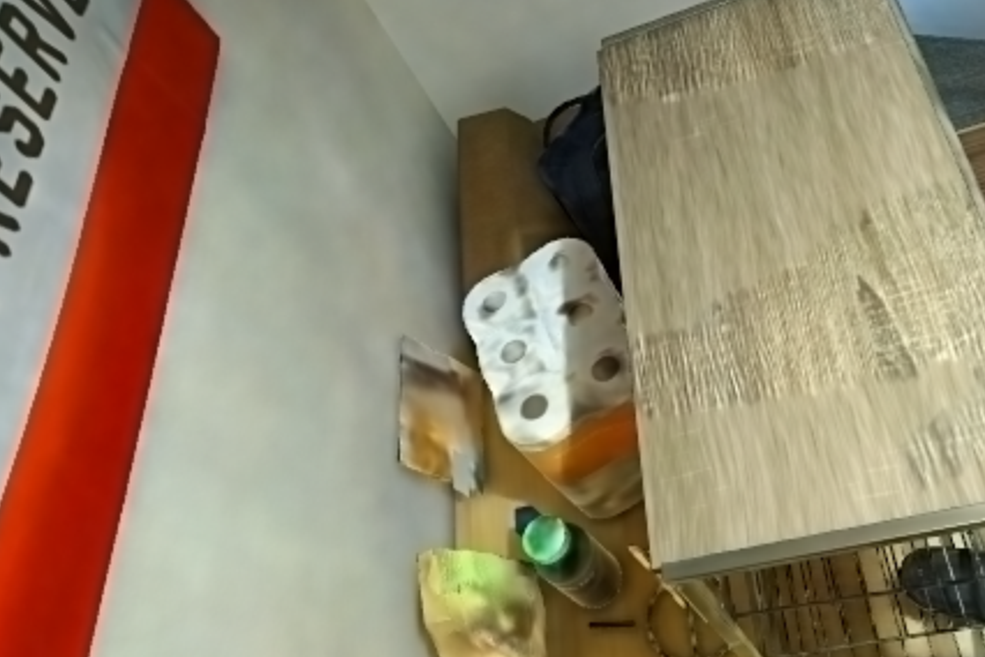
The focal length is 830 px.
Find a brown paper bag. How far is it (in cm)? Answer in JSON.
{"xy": [495, 641], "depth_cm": 113.4}
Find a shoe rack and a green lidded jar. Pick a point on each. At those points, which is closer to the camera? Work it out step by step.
Shoe rack: at (794, 121), depth ≈ 78.9 cm
Green lidded jar: at (563, 547), depth ≈ 112.8 cm
Comparison: 78.9 < 112.8
Answer: shoe rack
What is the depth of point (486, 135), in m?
1.816
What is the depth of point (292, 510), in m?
1.024
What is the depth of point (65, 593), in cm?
68.7
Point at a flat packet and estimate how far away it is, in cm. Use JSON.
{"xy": [431, 392], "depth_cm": 143.2}
